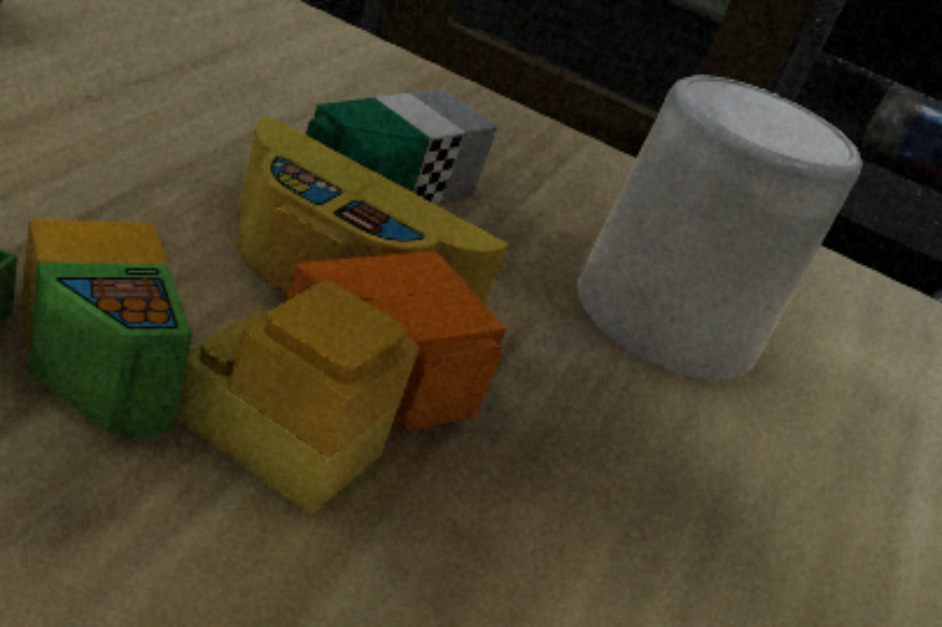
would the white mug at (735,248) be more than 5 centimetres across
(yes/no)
Yes.
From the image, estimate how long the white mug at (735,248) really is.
10.2 centimetres.
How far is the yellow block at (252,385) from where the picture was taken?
25.2 centimetres.
